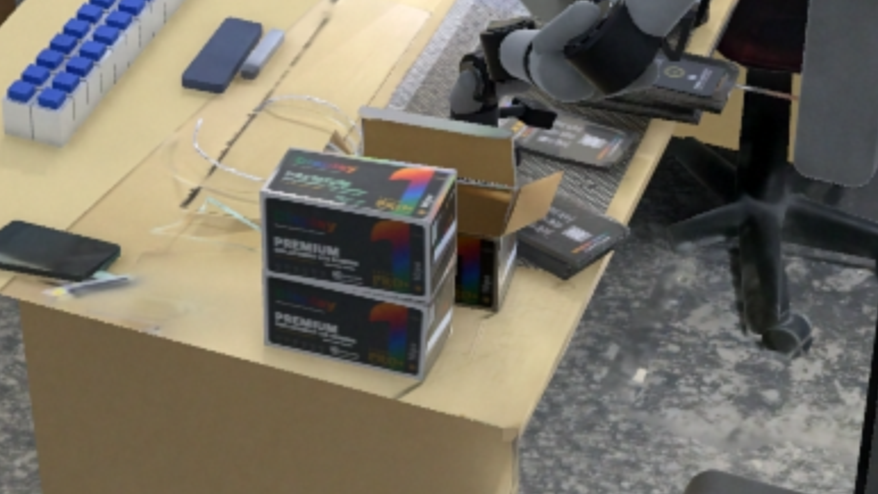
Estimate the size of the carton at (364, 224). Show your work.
Actual span ≈ 22.1 cm
Edges: (259, 210), (457, 237)
Span in the image = √((457 - 259)² + (237 - 210)²) = 200 px
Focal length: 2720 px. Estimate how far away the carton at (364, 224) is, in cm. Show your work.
Depth = focal length · actual span / span in the image = 2720 · 22.1 / 200 = 300.6 cm
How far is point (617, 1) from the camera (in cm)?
275.1
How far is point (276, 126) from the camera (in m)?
3.375
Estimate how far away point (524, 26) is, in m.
3.014
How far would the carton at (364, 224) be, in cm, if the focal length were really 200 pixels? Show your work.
Depth = focal length · actual span / span in the image = 200 · 22.1 / 200 = 22.1 cm
